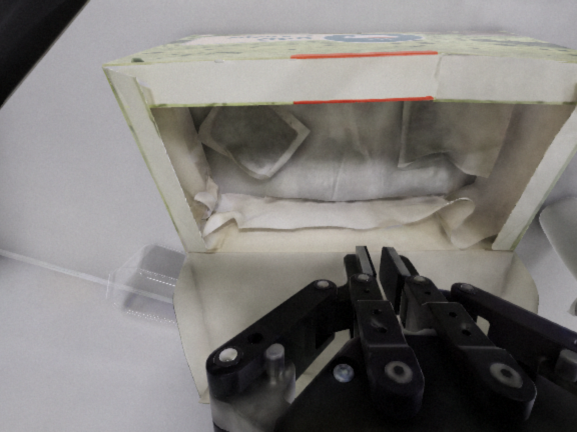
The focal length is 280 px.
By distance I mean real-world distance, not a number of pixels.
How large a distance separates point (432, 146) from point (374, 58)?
0.100 metres

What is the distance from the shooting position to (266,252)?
0.218 metres

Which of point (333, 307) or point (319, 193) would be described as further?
point (319, 193)

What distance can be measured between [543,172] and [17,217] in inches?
21.47

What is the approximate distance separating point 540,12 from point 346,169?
0.193 m

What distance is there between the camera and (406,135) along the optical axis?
204 millimetres

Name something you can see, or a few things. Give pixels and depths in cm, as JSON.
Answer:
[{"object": "tea bag", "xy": [259, 150], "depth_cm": 20.9}]

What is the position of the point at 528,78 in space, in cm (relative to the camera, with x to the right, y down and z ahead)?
(11.6, -6.6, 12.0)

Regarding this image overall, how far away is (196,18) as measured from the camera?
232mm

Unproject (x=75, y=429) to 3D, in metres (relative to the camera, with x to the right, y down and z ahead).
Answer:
(-0.235, 0.241, 0.353)

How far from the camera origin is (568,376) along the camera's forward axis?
0.237 ft

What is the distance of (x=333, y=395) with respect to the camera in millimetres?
69

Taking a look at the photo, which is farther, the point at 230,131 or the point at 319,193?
the point at 319,193

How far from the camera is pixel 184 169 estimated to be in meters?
0.215

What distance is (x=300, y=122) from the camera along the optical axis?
0.204 meters

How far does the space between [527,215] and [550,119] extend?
0.203 ft

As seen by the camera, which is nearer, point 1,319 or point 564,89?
point 564,89

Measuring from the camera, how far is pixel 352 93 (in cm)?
13.4
